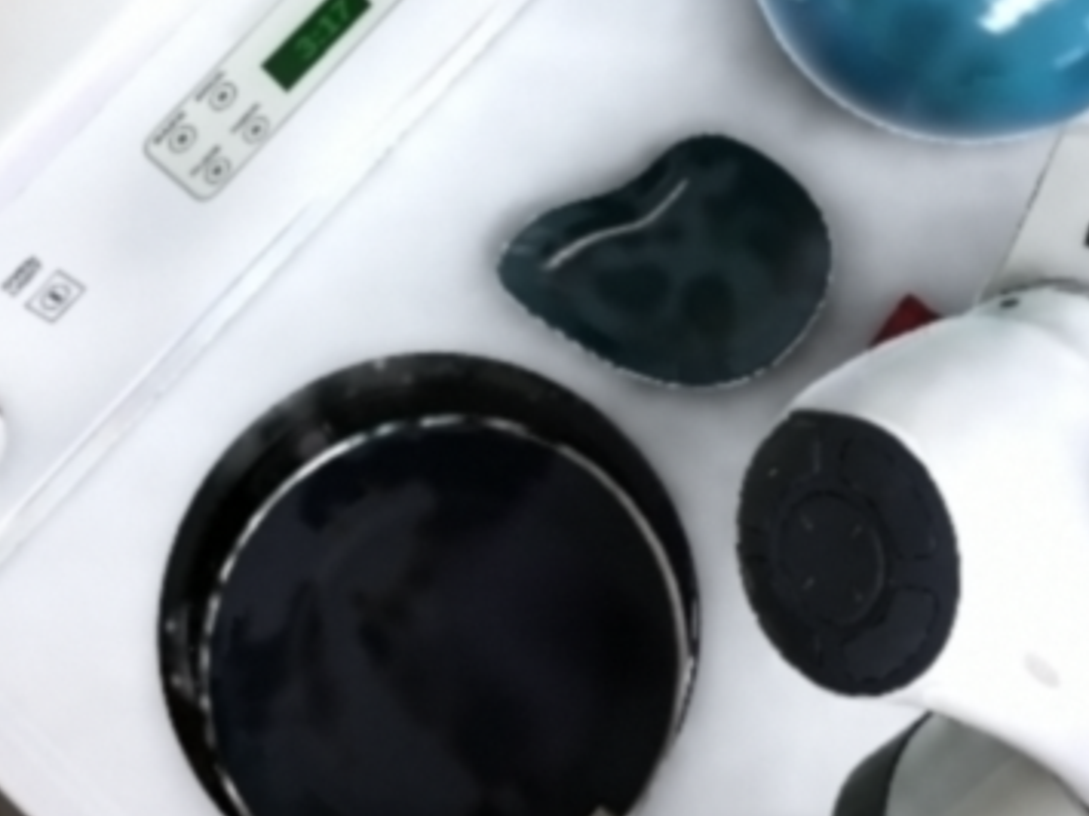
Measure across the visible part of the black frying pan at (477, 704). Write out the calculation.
True size ≈ 20.9 cm
Edges: (200, 661), (686, 661)
Apparent size = 686 − 200 = 486 px
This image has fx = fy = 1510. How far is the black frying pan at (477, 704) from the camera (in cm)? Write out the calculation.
Depth = focal length × true size ÷ apparent size = 1510 × 20.9 ÷ 486 = 64.9 cm
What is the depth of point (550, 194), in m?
0.72
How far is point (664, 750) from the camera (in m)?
0.64
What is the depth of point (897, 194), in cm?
71.4
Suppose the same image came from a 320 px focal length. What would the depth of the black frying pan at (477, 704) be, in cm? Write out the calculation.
Depth = focal length × true size ÷ apparent size = 320 × 20.9 ÷ 486 = 13.8 cm
